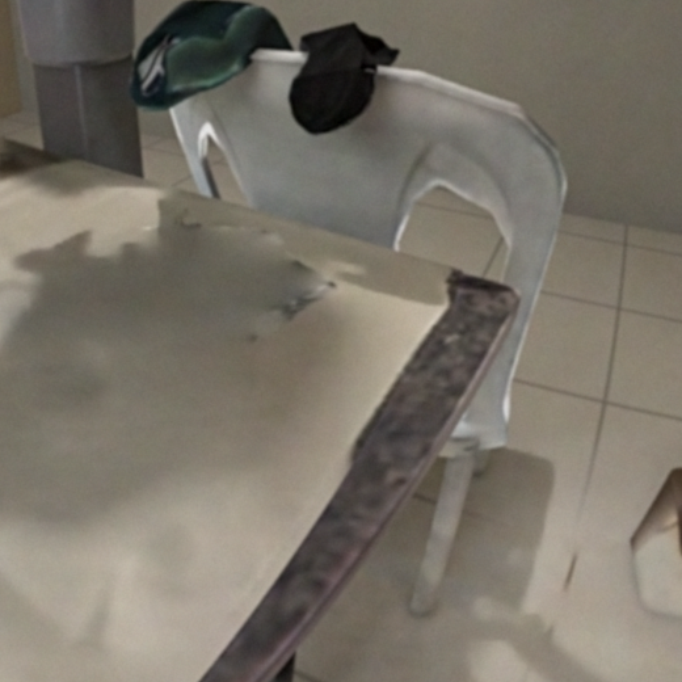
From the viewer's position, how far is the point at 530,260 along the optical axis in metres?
0.594

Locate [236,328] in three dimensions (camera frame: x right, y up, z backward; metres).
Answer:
(-0.074, 0.009, -0.453)

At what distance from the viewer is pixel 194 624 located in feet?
0.872

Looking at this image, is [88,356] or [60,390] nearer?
[60,390]

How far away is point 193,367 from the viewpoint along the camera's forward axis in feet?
1.359

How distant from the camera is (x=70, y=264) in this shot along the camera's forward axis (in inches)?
20.10

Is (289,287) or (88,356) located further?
(289,287)

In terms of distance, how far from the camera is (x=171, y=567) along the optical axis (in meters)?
0.290

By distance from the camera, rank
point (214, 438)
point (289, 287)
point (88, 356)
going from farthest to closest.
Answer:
point (289, 287) → point (88, 356) → point (214, 438)

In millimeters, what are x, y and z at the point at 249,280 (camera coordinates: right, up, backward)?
(-74, 49, -508)

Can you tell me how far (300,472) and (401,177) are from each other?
0.289 metres

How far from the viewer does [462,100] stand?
0.459 meters

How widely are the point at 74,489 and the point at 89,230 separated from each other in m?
0.326

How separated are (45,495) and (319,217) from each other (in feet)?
1.254

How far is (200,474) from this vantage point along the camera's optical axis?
34.1 centimetres

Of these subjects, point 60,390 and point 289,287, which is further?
point 289,287

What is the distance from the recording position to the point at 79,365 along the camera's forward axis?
0.404 m

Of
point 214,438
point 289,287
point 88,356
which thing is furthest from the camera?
point 289,287

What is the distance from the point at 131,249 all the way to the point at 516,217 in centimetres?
34.6

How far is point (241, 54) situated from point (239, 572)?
40.2cm

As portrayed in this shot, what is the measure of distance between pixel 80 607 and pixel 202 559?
62 mm

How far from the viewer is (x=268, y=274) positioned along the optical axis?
516 millimetres

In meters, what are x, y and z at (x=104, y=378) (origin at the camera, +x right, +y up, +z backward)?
(-0.152, -0.029, -0.397)
